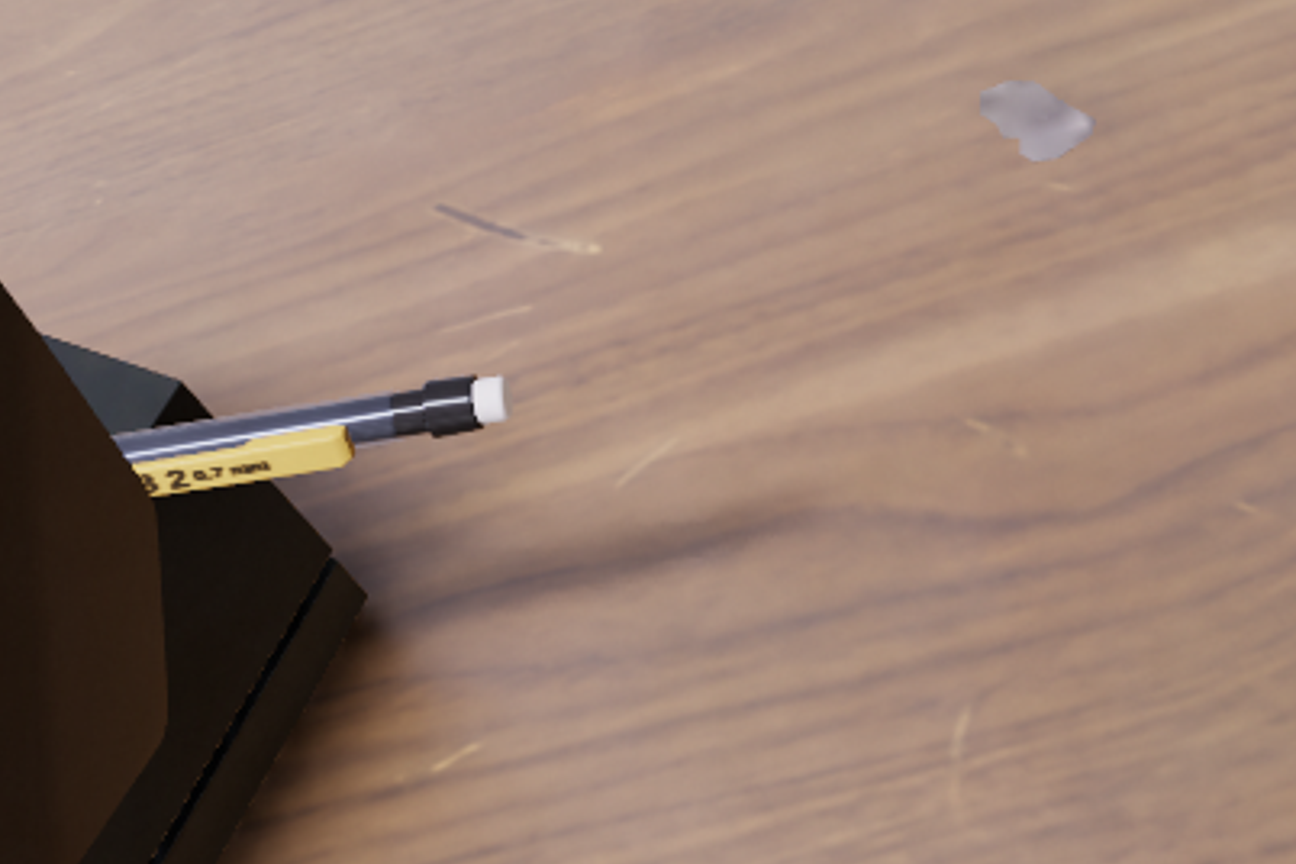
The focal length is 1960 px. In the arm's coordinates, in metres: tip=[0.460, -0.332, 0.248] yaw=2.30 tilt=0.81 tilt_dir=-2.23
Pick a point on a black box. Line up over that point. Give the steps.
Black box: pixel (246, 768)
Spot straight below the gripper: below the picture
Offset right in the picture ~ -0.137 m
Offset up in the picture ~ 0.072 m
Picture right, in the arm's axes = (cos(yaw), sin(yaw)) = (cos(2.30), sin(2.30)) = (-0.666, 0.746)
Picture up, in the arm's axes = (-sin(yaw), cos(yaw)) = (-0.746, -0.666)
Move = offset right * picture right + offset up * picture up = -0.137 * (-0.666, 0.746) + 0.072 * (-0.746, -0.666) = (0.038, -0.150) m
Goal = tip + move = (0.460, -0.332) + (0.038, -0.150) = (0.498, -0.482) m
Distance to move = sqrt(0.038**2 + (-0.150)**2) = 0.155 m
Already lined up (within 0.02 m)? 0.155 >= 0.02, so no
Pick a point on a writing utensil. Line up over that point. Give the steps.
Writing utensil: pixel (327, 427)
Spot straight below the gripper: below the picture
Offset right in the picture ~ -0.094 m
Offset up in the picture ~ 0.090 m
Picture right, in the arm's axes = (cos(yaw), sin(yaw)) = (cos(2.30), sin(2.30)) = (-0.666, 0.746)
Picture up, in the arm's axes = (-sin(yaw), cos(yaw)) = (-0.746, -0.666)
Move = offset right * picture right + offset up * picture up = -0.094 * (-0.666, 0.746) + 0.090 * (-0.746, -0.666) = (-0.005, -0.130) m
Goal = tip + move = (0.460, -0.332) + (-0.005, -0.130) = (0.455, -0.462) m
Distance to move = sqrt((-0.005)**2 + (-0.130)**2) = 0.130 m
Already lined up (within 0.02 m)? 0.130 >= 0.02, so no
